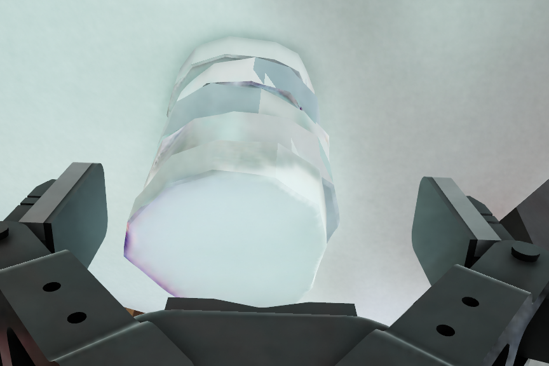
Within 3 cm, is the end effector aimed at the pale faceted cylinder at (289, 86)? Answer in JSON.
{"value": true}
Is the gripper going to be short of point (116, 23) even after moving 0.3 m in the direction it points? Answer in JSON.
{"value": false}
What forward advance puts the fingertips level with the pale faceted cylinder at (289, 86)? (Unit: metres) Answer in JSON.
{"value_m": 0.109}
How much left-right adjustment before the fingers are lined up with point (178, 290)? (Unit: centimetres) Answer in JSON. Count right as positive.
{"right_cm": -3.8}
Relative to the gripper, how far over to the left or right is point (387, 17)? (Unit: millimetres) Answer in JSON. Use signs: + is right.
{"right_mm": 62}
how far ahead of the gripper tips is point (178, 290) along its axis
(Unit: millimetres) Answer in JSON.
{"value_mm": 59}
